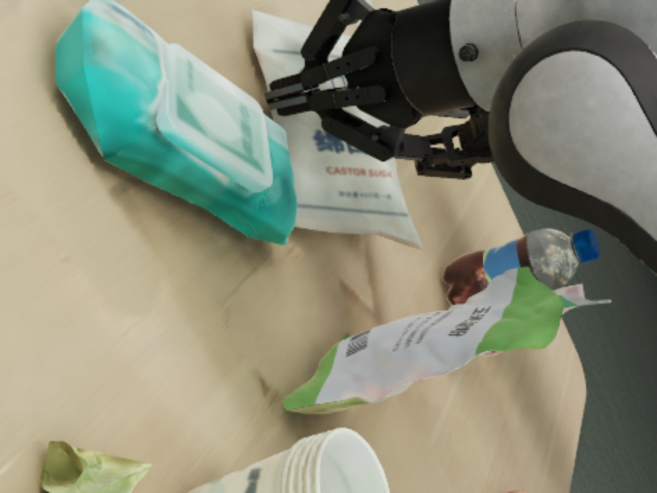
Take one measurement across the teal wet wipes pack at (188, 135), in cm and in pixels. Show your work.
True size: about 18.8 cm
Edge pixels: (57, 42), (296, 211)
Apparent size = sqrt((296 - 57)^2 + (211 - 42)^2) = 293 px
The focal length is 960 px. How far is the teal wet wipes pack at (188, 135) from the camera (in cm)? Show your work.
Depth = focal length * true size / apparent size = 960 * 18.8 / 293 = 61.6 cm
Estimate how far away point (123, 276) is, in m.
0.546
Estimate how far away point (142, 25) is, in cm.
55.9
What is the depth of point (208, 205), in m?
0.622
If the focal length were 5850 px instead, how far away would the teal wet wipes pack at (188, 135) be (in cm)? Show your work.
Depth = focal length * true size / apparent size = 5850 * 18.8 / 293 = 375.4 cm
